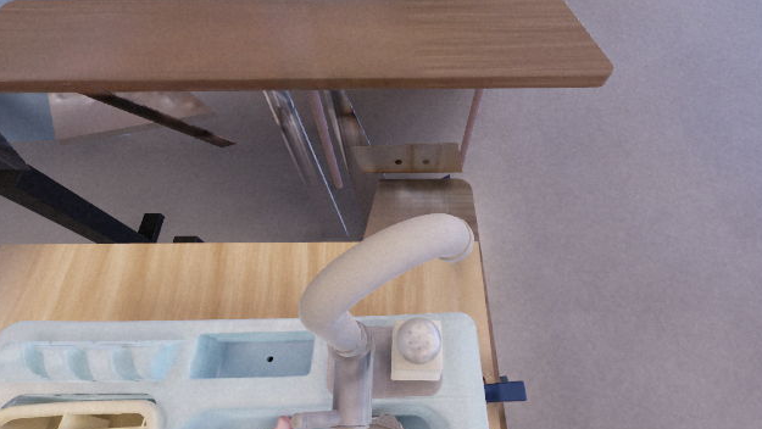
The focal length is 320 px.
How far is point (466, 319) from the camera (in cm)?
27.3
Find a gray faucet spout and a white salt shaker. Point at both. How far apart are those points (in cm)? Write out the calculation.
Gray faucet spout: at (446, 233), depth ≈ 13.1 cm
White salt shaker: at (410, 346), depth ≈ 17.7 cm
Gap across the image ≈ 6.1 cm
Depth gap = 17.7 − 13.1 = 4.6 cm
Distance = √(gap across the image² + depth gap²) = √(6.1² + 4.6²) = 7.6 cm
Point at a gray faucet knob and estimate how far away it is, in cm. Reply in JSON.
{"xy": [333, 417], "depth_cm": 19.0}
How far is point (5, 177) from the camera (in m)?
0.73
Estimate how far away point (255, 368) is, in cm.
29.1
